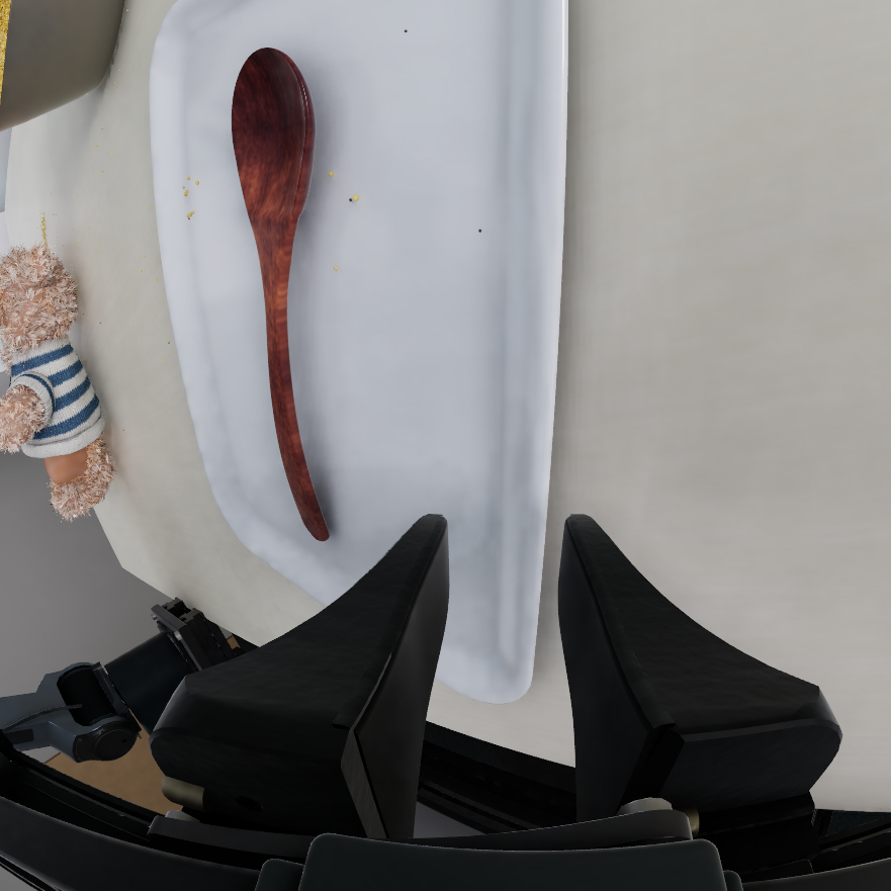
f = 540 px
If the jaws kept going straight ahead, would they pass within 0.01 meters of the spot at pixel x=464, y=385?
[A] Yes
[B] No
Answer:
[B] No
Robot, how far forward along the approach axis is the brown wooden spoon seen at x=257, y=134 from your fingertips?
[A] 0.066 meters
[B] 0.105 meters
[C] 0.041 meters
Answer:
[A] 0.066 meters
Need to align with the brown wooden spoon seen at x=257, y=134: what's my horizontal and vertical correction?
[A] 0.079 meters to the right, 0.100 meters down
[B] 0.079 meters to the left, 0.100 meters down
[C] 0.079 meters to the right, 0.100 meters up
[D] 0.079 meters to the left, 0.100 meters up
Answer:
[D] 0.079 meters to the left, 0.100 meters up
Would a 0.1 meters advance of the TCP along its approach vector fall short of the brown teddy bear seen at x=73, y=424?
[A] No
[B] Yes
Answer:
[B] Yes
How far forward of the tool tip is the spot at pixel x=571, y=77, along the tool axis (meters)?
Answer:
0.021 meters
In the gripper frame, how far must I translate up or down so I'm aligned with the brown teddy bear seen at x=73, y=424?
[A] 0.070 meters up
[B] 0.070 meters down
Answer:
[B] 0.070 meters down
